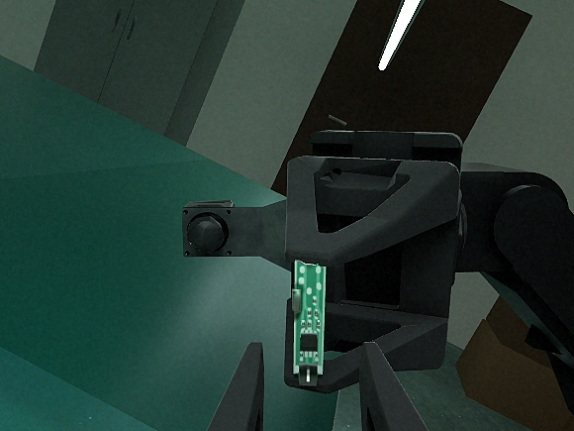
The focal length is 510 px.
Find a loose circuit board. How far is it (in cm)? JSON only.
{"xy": [305, 346], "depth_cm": 14.5}
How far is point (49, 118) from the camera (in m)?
1.010
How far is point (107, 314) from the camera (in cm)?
44.8
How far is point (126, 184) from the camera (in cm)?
82.8
